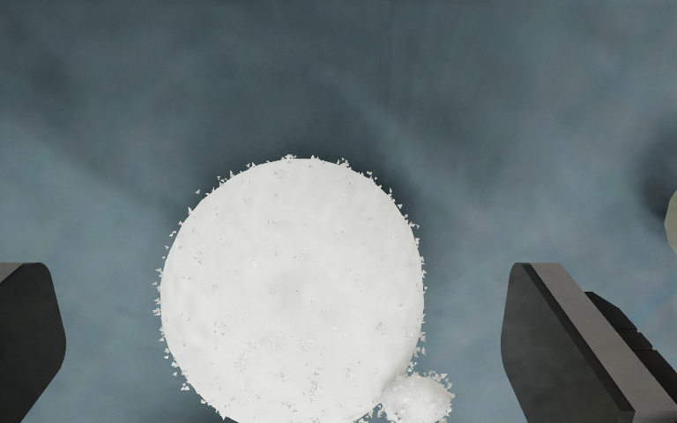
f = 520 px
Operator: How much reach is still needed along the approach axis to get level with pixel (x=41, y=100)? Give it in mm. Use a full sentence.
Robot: Pixel (x=41, y=100) lies ahead of the gripper tips, along the gripper axis, by 43 millimetres.
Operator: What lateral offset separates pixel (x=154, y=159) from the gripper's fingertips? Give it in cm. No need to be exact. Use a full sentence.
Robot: Relative to the jaws, the side-to-side position of pixel (x=154, y=159) is 4 centimetres left.
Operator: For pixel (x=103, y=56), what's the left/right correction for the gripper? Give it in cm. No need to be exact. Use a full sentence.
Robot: The lateral move that lines the hand up with pixel (x=103, y=56) is 4 centimetres left.
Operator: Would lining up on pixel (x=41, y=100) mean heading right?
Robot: No.
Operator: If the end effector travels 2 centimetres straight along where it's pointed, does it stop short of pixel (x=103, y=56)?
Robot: Yes.
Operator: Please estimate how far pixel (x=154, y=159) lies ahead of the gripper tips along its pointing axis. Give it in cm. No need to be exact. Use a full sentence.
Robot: Projected onto the approach axis, the distance from the fingertips to pixel (x=154, y=159) comes to 4 centimetres.
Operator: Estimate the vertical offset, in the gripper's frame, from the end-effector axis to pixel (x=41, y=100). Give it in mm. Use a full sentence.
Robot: The up/down move of the end effector in its own frame that lines it up with pixel (x=41, y=100) is 29 millimetres up.
